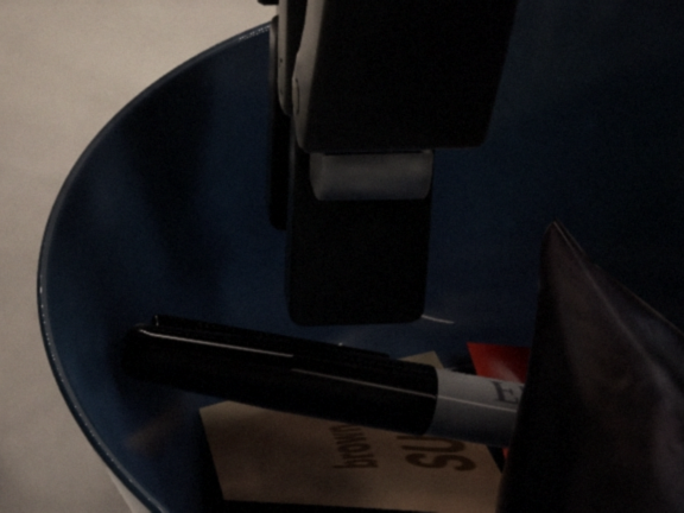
Measured in 3D, the distance from the pen located at (428, 392) to the point at (511, 491) is three centimetres.
In this image, the depth of the pen located at (428, 392) is roughly forty-eight centimetres.
The vector from the point at (352, 124) to the point at (434, 46) has a length of two centimetres.
In this image, the depth of the point at (511, 491) is roughly forty-five centimetres.
